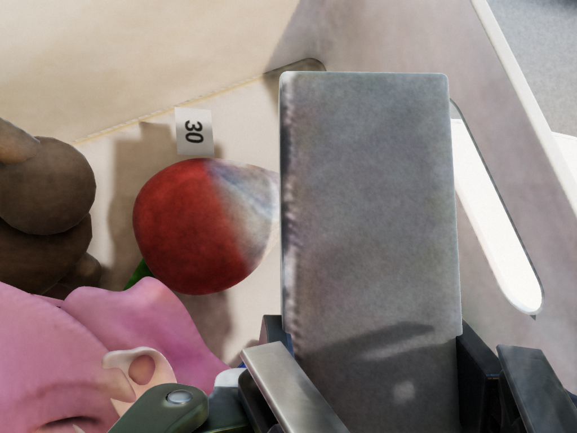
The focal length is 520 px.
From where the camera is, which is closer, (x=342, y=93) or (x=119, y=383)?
(x=342, y=93)

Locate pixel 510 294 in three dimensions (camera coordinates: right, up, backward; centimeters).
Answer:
(10.1, -3.5, -23.5)

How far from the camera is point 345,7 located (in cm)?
28.0

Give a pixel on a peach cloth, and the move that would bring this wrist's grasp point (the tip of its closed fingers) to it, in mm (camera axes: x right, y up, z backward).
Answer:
(117,357), offset (-90, -17, -43)

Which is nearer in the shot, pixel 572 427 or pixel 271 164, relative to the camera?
pixel 572 427

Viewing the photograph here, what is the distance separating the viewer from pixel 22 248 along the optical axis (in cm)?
24.6

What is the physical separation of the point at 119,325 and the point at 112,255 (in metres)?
0.113

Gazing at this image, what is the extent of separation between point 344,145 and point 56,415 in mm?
148

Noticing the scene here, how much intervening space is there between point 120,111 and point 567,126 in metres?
1.579

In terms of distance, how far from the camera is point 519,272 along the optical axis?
13.33 inches

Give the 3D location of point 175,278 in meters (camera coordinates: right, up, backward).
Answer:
(-0.056, -0.031, -0.258)

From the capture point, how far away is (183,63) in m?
0.288

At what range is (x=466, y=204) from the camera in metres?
0.242

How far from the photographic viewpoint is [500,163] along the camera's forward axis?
0.674ft

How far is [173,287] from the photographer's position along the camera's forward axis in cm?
26.7

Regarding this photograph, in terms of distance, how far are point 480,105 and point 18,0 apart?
185 mm

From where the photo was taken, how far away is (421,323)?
143 millimetres

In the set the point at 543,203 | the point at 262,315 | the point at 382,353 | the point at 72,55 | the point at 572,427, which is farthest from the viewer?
the point at 262,315
